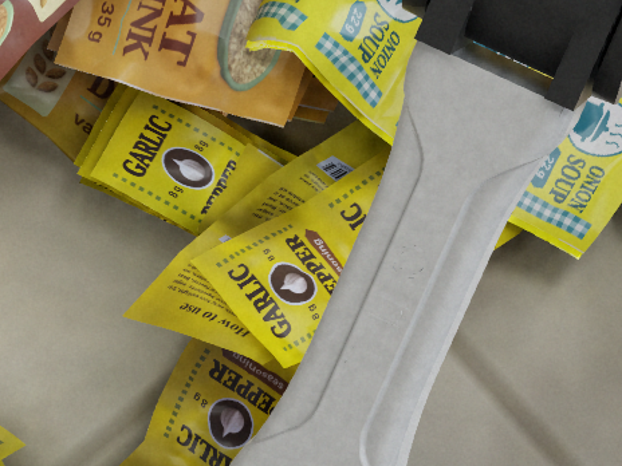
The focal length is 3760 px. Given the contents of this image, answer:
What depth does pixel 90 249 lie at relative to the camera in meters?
1.834

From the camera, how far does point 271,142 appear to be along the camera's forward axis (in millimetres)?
1854

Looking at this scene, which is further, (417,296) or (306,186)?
(306,186)

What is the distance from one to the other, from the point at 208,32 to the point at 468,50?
0.361 m

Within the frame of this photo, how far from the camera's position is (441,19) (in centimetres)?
140.8

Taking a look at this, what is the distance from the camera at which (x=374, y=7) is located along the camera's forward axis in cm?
176.7

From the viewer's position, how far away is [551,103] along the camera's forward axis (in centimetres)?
140.7

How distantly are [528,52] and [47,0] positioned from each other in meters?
0.397

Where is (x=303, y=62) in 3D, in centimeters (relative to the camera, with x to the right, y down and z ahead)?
(-0.3, -8.0, 175.4)

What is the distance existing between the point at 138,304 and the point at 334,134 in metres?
0.175

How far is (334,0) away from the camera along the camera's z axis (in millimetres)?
1749

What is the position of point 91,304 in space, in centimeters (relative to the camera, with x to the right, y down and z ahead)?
(-10.6, 3.5, 182.5)

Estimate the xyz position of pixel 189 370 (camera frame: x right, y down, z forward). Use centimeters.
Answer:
(-5.8, 6.6, 180.9)

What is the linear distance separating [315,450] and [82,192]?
1.411 ft

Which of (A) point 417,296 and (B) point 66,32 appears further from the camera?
(B) point 66,32

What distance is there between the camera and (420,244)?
1.424 meters

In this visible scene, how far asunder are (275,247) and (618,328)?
186 mm

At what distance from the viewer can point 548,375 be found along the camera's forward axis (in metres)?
1.820

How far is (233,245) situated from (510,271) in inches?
6.31

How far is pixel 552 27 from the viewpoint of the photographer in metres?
1.402
